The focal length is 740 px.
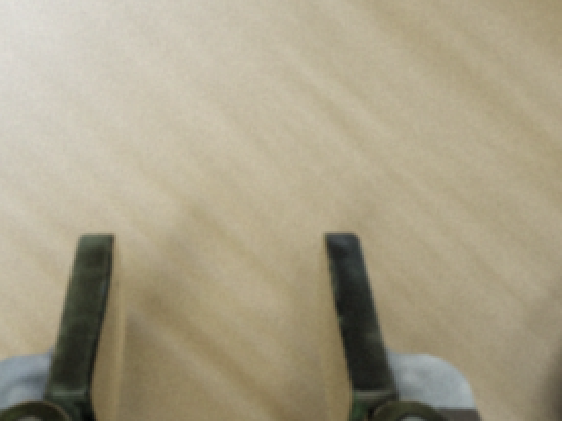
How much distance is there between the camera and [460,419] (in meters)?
0.112

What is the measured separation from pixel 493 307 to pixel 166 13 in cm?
13.1

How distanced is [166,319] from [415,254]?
76 millimetres

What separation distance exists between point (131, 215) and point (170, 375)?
4.8cm

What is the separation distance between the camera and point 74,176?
20.0 centimetres

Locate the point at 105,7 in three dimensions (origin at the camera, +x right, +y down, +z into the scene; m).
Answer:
(-0.048, -0.056, 0.197)

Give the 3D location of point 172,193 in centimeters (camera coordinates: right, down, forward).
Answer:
(-3.1, -0.5, 20.7)

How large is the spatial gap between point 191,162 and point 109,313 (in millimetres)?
90

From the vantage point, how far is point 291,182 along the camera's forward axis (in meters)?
0.214

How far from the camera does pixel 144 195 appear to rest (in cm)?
20.5

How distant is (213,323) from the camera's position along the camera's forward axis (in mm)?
214

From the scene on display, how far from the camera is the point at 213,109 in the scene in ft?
0.677

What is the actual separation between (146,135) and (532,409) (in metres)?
0.146

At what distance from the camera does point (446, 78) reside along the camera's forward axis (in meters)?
0.219

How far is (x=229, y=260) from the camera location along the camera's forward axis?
21.3 centimetres

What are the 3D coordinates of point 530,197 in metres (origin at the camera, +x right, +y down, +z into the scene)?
(0.075, -0.004, 0.229)

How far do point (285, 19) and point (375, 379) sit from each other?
0.408 feet

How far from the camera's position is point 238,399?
218mm
